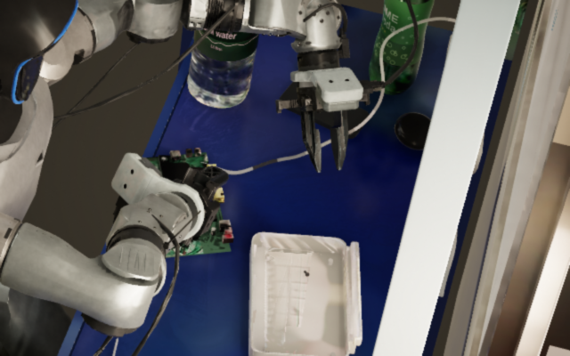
Q: I'd like the distance from the camera to point (4, 228).
A: The camera is 6.6 feet from point (4, 228).
Q: From the camera, how far is point (346, 287)?
A: Somewhere near 8.0 feet.
Q: quick q: point (397, 131) farther from cam than point (69, 19)? Reply YES or NO.
A: YES.
Q: If I'm looking through this camera, how far away is point (41, 300)?
A: Around 8.3 feet.
Q: what is distance of point (320, 155) to the camera
A: Looks like 7.9 feet.
Q: Looking at this photo, what's the depth of point (354, 130)?
A: Somewhere near 8.6 feet.
